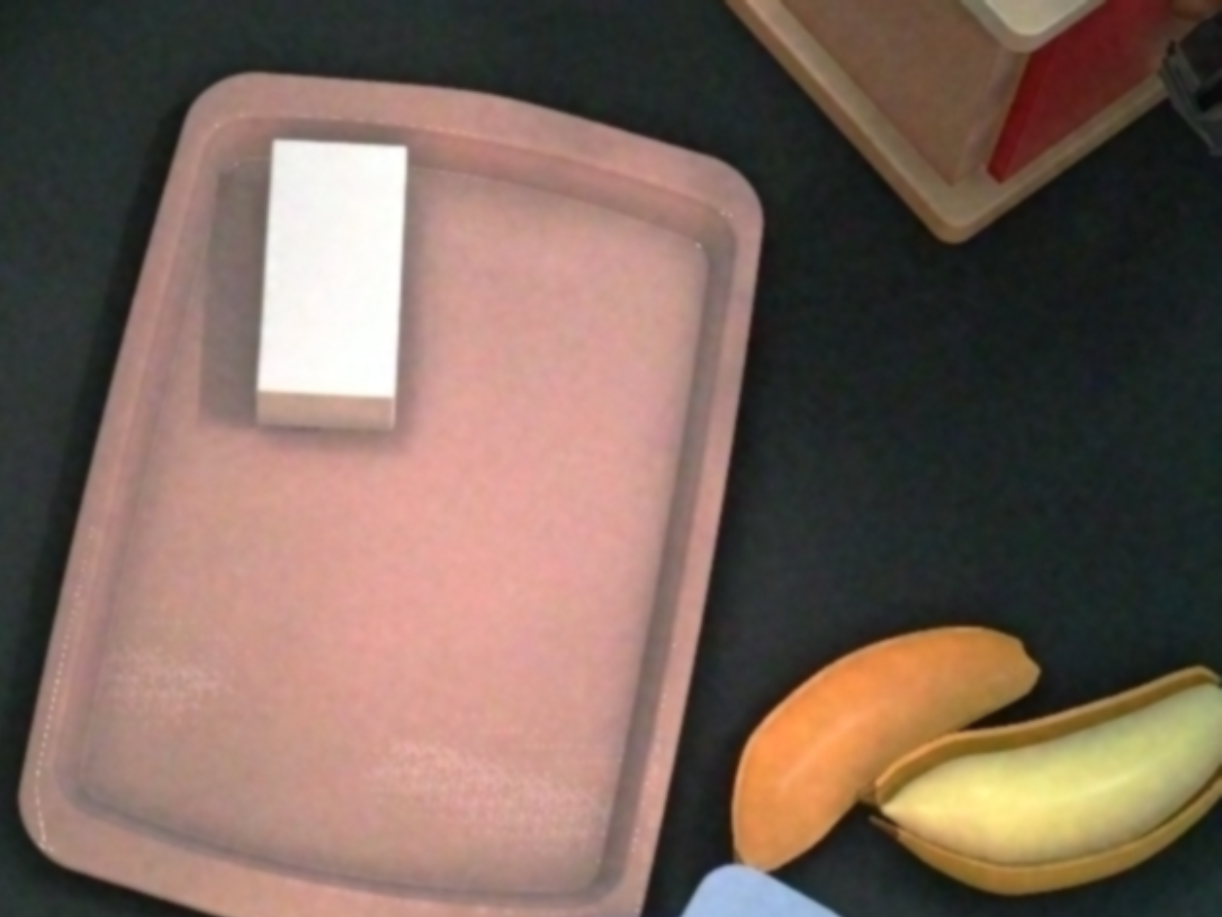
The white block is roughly 3.4 cm across.
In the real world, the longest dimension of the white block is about 7.2 cm.
